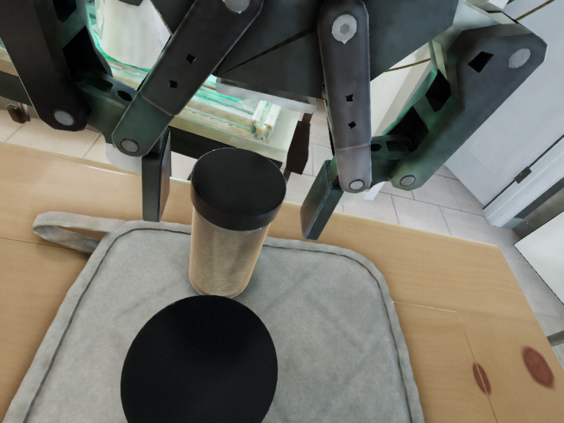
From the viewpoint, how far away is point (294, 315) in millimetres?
198

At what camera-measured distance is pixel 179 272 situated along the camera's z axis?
0.646 ft

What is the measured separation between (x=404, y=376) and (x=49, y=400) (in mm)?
191

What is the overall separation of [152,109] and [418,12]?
7.7 centimetres

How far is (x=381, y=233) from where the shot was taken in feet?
0.920

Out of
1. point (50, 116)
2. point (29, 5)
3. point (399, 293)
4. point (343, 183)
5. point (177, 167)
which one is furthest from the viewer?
point (177, 167)

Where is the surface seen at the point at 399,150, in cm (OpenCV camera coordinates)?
(4.6, -2.4, 12.1)

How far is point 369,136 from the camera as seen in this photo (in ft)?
0.318

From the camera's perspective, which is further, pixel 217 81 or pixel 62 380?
pixel 62 380

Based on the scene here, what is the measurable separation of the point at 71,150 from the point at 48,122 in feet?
5.176

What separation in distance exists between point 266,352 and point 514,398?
0.719 feet

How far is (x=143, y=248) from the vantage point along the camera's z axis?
20.0 cm

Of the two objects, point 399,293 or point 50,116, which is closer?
point 50,116

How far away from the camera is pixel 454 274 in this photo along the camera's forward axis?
272 mm

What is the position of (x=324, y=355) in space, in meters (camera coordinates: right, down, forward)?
(0.026, 0.087, 0.186)

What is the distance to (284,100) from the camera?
0.309ft

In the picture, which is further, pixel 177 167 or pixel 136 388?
pixel 177 167

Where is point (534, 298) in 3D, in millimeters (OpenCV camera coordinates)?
(1252, 432, 1535)

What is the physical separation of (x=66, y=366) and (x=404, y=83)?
1.473 metres

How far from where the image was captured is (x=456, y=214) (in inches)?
72.06

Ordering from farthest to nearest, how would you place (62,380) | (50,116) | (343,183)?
1. (62,380)
2. (343,183)
3. (50,116)

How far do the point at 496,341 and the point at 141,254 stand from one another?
26.7cm

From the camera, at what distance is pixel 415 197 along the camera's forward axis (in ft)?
6.016
